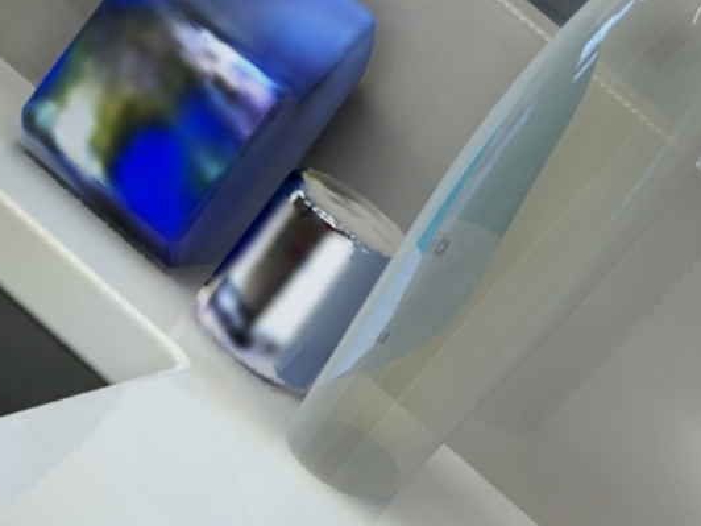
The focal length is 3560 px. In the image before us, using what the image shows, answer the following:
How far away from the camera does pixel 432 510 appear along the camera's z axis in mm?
908

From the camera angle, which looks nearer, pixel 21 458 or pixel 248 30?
pixel 21 458

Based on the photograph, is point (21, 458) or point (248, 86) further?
point (248, 86)

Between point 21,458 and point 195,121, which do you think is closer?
point 21,458

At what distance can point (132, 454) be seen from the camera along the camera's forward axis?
80.6 centimetres

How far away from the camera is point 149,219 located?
3.012 feet

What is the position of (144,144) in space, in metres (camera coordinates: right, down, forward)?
(-0.053, -0.031, 0.917)

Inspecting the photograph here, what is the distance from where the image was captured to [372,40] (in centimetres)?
93.3

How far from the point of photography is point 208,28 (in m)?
0.915

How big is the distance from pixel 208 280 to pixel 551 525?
117 mm

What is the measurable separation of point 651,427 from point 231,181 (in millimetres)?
130

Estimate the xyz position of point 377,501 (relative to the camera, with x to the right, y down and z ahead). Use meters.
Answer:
(0.007, 0.059, 0.887)

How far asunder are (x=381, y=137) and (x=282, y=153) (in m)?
0.033

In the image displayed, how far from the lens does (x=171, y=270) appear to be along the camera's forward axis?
0.934 m

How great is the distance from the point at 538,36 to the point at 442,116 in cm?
3.4

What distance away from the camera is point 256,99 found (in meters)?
0.907

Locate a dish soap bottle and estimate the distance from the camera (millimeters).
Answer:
(684,27), 830 millimeters

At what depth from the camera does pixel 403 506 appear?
2.940 feet
